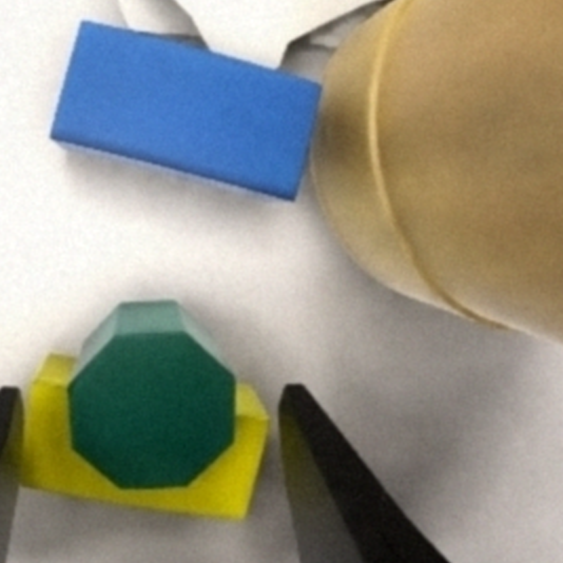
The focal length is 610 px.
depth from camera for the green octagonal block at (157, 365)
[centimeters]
13.1
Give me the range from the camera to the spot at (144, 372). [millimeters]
130
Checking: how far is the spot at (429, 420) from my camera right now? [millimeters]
197
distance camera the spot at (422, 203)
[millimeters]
116
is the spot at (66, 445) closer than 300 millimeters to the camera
yes
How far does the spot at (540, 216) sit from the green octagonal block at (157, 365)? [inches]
3.4
